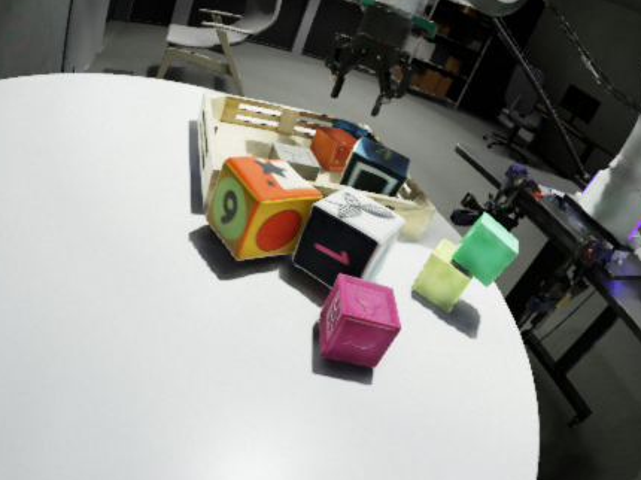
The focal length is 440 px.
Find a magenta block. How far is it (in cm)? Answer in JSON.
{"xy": [370, 328], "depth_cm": 36.3}
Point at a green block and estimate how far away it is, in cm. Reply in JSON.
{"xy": [488, 264], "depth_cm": 46.2}
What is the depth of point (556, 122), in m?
1.108
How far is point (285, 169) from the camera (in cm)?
44.1
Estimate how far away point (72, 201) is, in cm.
41.9
